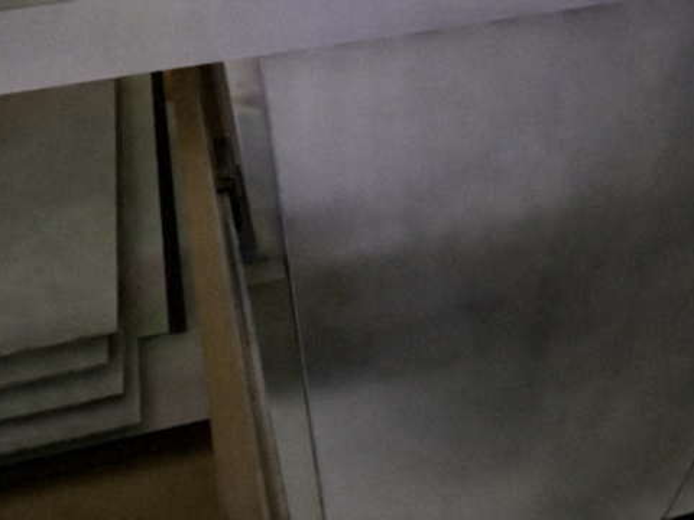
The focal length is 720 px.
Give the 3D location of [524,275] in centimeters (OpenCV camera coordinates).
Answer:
(12.9, 1.1, 52.0)

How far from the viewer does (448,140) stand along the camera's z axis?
0.422 meters

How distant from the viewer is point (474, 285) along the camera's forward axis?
1.690 feet

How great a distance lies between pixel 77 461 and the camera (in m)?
0.307

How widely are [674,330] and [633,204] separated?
0.177 meters

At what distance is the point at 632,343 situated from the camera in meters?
0.615

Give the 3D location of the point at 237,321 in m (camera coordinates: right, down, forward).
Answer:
(-0.049, 0.027, 0.320)

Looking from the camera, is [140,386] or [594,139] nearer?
[140,386]

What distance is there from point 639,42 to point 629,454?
19.81 inches

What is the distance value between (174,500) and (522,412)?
42.1 centimetres

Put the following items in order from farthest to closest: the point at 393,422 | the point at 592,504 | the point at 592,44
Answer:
the point at 592,504
the point at 393,422
the point at 592,44

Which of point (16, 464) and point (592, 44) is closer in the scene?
point (16, 464)

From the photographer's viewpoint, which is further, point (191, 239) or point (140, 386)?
point (140, 386)

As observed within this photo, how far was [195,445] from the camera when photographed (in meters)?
0.319

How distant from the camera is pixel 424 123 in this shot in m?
0.409

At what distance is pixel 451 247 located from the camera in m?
0.483

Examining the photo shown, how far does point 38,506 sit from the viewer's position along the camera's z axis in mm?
302

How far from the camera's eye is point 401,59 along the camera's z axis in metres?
0.379

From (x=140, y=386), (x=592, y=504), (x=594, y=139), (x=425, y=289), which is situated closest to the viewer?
(x=140, y=386)

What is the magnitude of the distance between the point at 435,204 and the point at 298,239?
9.0cm

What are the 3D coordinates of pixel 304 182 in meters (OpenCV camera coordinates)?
(-0.025, -0.045, 0.418)

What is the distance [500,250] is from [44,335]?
0.984 feet

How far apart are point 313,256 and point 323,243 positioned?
1.2 cm
